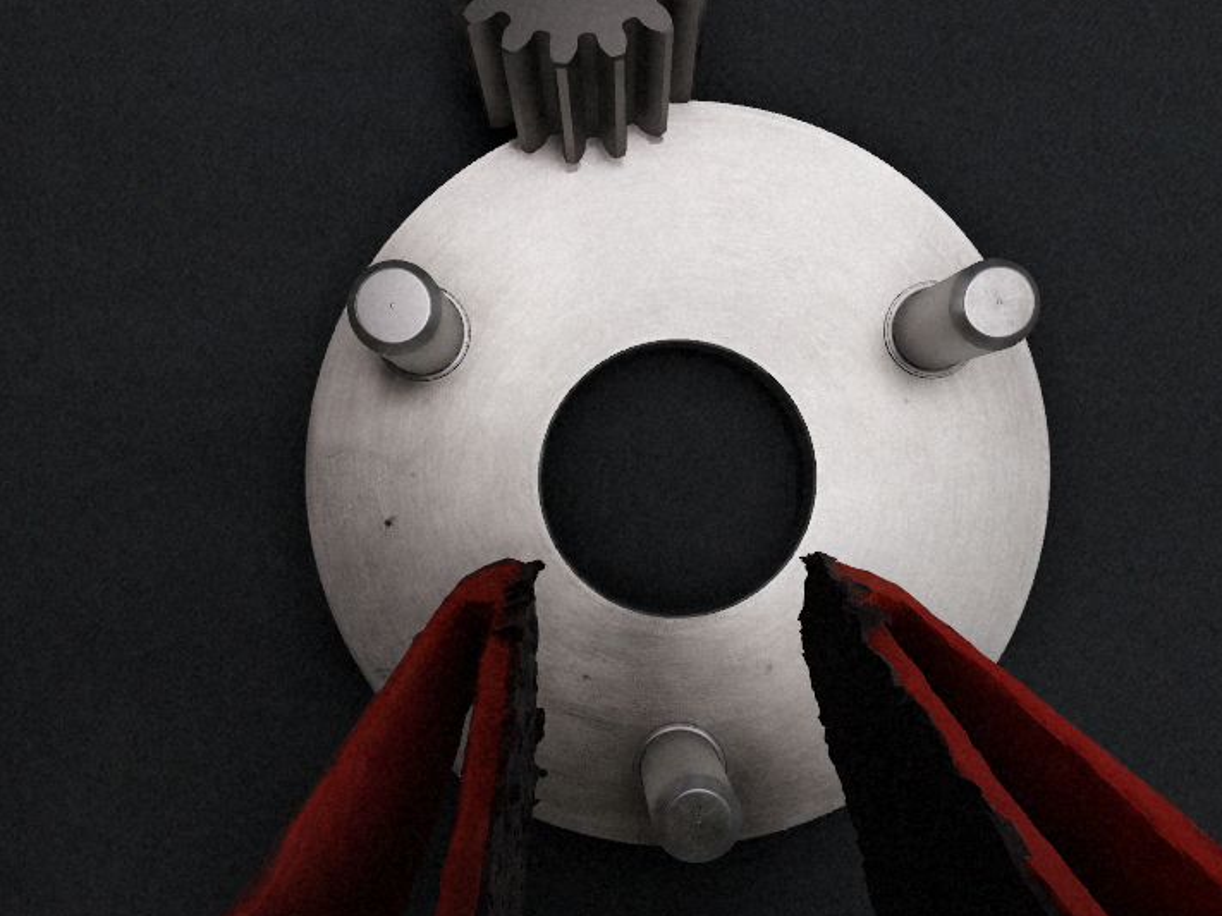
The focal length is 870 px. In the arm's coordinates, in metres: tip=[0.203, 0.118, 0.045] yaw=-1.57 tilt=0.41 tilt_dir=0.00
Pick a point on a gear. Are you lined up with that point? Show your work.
Gear: pixel (576, 35)
Where the gripper would land: (633, 562)
Offset right in the image ≈ -0.011 m
Offset up in the image ≈ 0.083 m
Image right, in the arm's axes = (cos(yaw), sin(yaw)) = (cos(-1.57), sin(-1.57)) = (0.001, -1.000)
Image up, in the arm's axes = (-sin(yaw), cos(yaw)) = (1.000, 0.001)
Move = offset right * image right + offset up * image up = -0.011 * (0.001, -1.000) + 0.083 * (1.000, 0.001) = (0.083, 0.011) m
Target = tip + move = (0.203, 0.118) + (0.083, 0.011) = (0.286, 0.129) m
Distance to move = sqrt(0.083^2 + 0.011^2) = 0.084 m
Lined up (within 0.02 m)? 0.084 >= 0.02, so no
